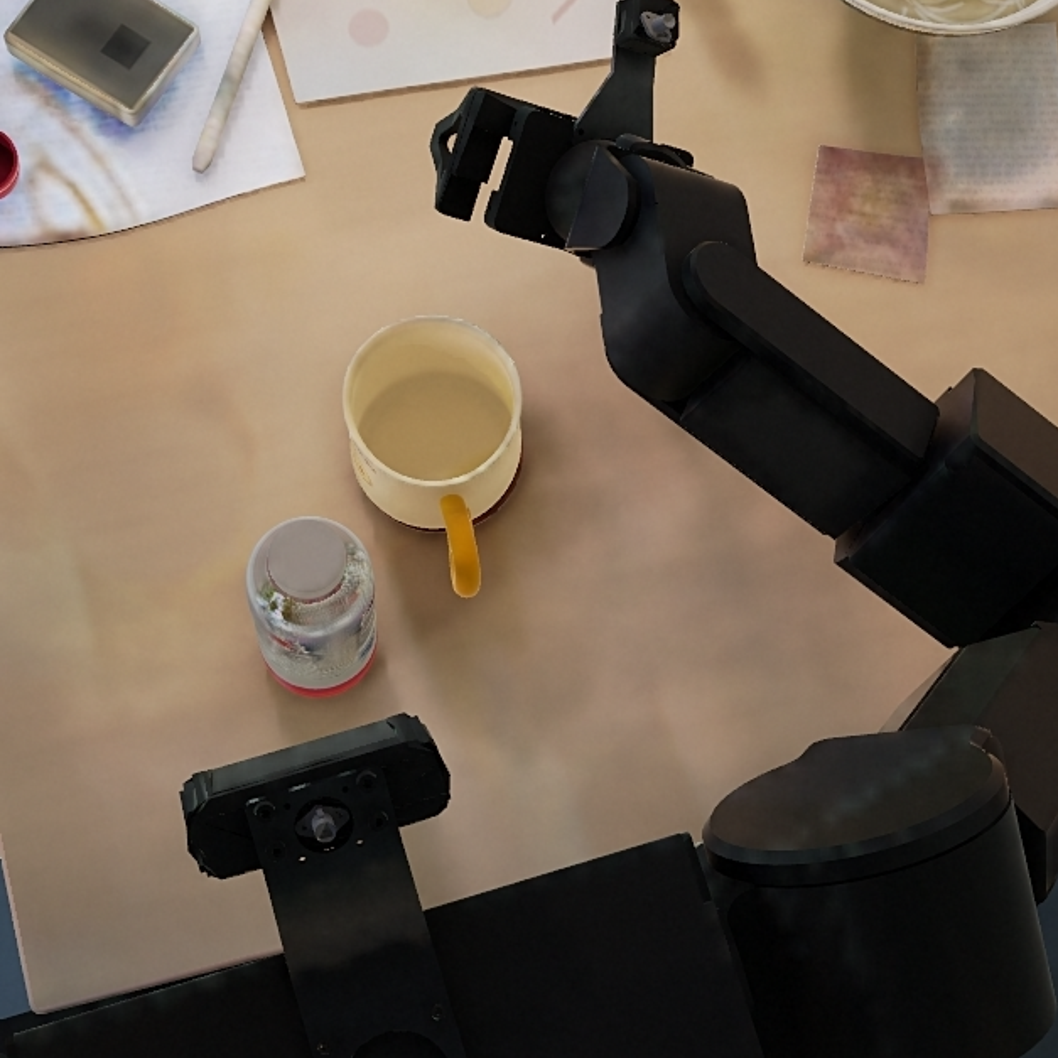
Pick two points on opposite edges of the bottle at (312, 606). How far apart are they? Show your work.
Real size: about 6.4 cm
Opposite edges: (251, 611), (376, 602)
Apparent size = sqrt((376 - 251)^2 + (611 - 602)^2) = 125 px
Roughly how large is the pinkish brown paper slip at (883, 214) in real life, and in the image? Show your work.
Real size: about 6.9 cm
Opposite edges: (810, 204), (927, 221)
Apparent size = sqrt((927 - 810)^2 + (221 - 204)^2) = 118 px
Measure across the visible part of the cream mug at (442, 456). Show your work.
Real size: about 9.1 cm
Opposite edges: (350, 456), (519, 456)
Apparent size = 519 - 350 = 169 px
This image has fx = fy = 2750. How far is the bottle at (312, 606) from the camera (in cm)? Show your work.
Distance = focal length * real size / apparent size = 2750 * 6.4 / 125 = 140.8 cm
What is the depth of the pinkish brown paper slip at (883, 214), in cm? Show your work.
Distance = focal length * real size / apparent size = 2750 * 6.9 / 118 = 160.8 cm
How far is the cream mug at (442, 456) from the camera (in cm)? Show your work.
Distance = focal length * real size / apparent size = 2750 * 9.1 / 169 = 148.1 cm
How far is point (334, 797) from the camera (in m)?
0.966
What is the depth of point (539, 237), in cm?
141.9
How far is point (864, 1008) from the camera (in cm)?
102.5
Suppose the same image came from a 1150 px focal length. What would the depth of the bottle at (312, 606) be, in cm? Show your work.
Distance = focal length * real size / apparent size = 1150 * 6.4 / 125 = 58.9 cm
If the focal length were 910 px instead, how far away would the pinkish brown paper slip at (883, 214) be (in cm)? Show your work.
Distance = focal length * real size / apparent size = 910 * 6.9 / 118 = 53.2 cm
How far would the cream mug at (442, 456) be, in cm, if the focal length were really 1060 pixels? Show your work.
Distance = focal length * real size / apparent size = 1060 * 9.1 / 169 = 57.1 cm
